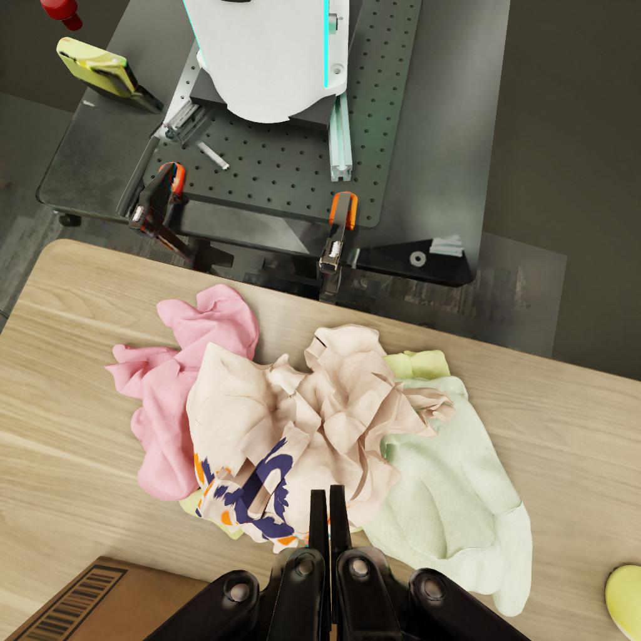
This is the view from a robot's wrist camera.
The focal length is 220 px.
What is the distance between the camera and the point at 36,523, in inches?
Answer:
Approximately 10.9 inches.
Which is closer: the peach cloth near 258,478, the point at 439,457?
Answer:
Going with the peach cloth near 258,478.
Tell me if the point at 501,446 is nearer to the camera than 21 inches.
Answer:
yes
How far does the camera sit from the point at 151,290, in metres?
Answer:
0.324 metres, roughly.
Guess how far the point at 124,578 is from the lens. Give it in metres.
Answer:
Depth: 0.250 metres.
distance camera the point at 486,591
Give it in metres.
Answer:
Close to 0.199 metres.
